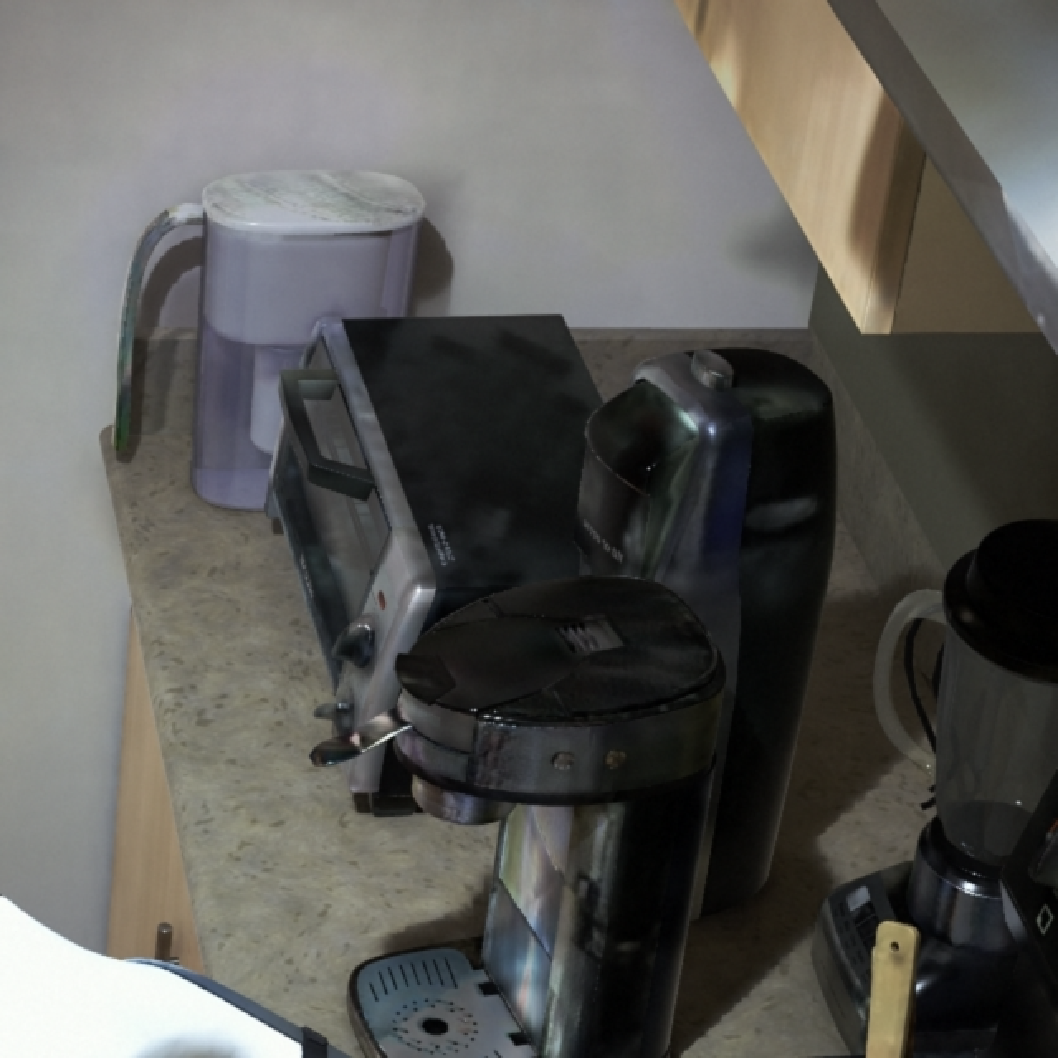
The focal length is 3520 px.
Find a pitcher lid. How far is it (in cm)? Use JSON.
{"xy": [255, 209], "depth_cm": 274.5}
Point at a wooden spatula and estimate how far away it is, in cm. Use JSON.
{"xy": [890, 1042], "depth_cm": 197.2}
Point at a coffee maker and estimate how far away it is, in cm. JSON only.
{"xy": [557, 700], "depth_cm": 215.1}
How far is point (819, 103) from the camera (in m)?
2.082
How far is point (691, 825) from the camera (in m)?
2.225
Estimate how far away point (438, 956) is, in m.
2.388
